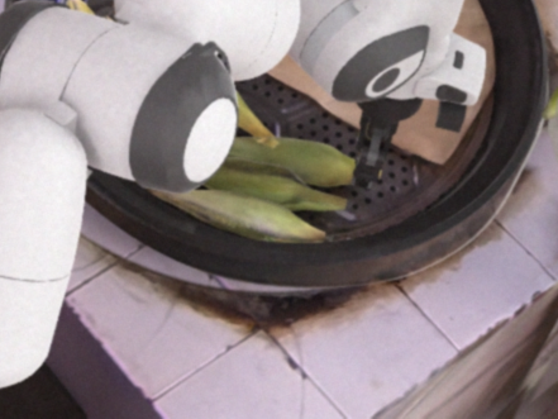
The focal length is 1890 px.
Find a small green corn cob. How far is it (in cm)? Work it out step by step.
Position in the image: (233, 172)
Opposite edges: (273, 202), (283, 165)
Apparent span = √((283 - 273)² + (202 - 165)²) = 38 px
True span ≈ 4.3 cm
Distance = focal length · true span / apparent span = 1890 · 4.3 / 38 = 213.9 cm
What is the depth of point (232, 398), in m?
1.933
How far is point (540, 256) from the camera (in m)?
2.078
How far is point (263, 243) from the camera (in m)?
2.002
